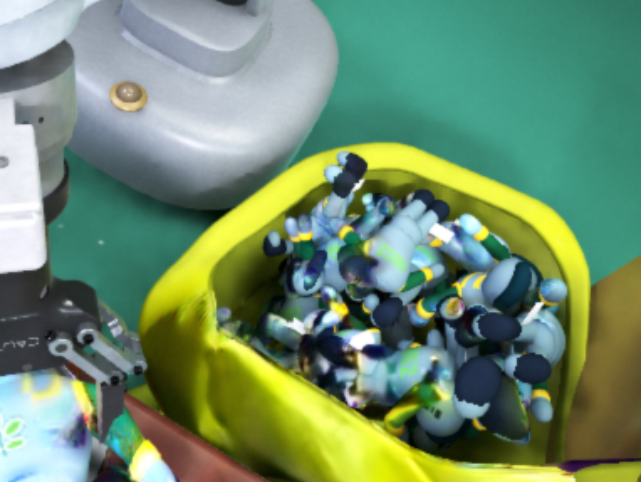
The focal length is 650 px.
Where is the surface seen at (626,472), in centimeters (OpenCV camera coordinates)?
(32.2, 24.3, 73.3)

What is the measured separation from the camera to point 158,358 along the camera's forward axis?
0.816 m

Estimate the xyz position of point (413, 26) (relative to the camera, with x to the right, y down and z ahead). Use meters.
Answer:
(0.264, -0.612, 1.839)

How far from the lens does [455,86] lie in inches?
69.63

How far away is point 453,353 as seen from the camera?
3.069 ft

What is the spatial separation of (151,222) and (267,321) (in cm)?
36.6

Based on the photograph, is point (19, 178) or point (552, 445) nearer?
point (19, 178)

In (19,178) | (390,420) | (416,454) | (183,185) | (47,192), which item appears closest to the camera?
(19,178)

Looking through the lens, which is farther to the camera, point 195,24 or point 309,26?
point 309,26

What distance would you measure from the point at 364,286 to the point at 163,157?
1.354 ft

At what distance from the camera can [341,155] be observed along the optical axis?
1.033m

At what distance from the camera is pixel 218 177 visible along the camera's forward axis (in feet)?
3.736

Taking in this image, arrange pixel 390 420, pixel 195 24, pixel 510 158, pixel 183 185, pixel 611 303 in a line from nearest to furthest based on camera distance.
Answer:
1. pixel 390 420
2. pixel 611 303
3. pixel 195 24
4. pixel 183 185
5. pixel 510 158

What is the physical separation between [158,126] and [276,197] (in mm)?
247

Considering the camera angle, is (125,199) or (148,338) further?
(125,199)

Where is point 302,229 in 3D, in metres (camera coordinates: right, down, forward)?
(-0.028, -0.019, 0.996)

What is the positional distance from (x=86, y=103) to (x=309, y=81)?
1.362 feet

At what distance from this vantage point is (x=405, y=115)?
1.652 metres

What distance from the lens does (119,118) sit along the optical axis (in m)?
1.073

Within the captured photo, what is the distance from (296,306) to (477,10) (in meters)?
1.313

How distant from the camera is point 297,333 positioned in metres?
1.051

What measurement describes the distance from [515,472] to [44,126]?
2.380ft

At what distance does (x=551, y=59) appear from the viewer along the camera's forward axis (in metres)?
1.968
